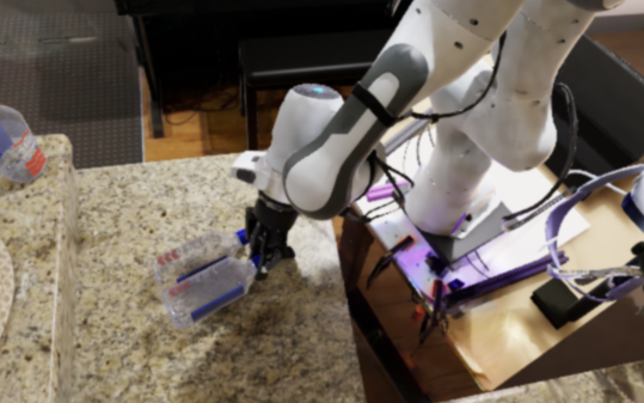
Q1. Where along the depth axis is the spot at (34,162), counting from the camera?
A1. 35in, roughly.

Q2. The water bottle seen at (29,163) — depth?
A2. About 35in from the camera.

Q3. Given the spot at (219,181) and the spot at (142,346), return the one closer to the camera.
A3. Pretty sure it's the spot at (142,346).

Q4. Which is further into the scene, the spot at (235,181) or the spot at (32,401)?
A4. The spot at (235,181) is farther.

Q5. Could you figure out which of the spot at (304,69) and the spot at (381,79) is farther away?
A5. The spot at (304,69), it's more distant.

